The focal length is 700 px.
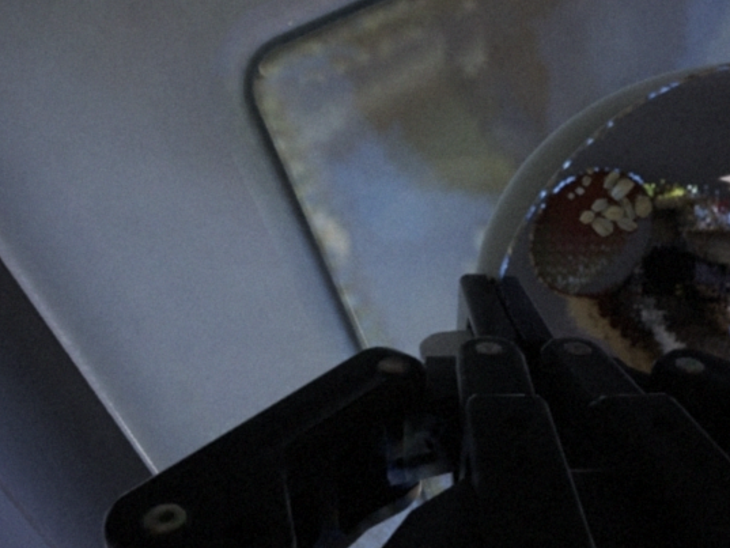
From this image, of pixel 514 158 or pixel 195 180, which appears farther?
pixel 514 158

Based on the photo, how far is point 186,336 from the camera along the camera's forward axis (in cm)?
23.5

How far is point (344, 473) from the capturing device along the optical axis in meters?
0.124

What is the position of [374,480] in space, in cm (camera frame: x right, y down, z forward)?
(0.2, 3.7, 12.4)

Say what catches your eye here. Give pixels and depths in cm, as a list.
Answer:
- oats (640, 207): 22.6 cm

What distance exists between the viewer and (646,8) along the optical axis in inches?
8.95

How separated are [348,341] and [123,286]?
0.264 feet

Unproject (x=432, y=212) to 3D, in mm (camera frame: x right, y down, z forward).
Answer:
(23, -21, 238)

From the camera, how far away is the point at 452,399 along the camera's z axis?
0.392 feet

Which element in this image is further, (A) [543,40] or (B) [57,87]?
(A) [543,40]

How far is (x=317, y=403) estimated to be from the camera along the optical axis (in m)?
0.109

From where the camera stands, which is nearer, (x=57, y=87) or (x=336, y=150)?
(x=57, y=87)

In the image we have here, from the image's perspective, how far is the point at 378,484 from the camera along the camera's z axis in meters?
0.124

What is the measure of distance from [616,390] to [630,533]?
0.099ft

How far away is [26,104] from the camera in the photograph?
0.640 ft

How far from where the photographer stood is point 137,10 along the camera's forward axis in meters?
0.193

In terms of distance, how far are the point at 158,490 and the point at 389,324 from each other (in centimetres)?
16.7

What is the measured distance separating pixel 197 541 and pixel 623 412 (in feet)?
0.196
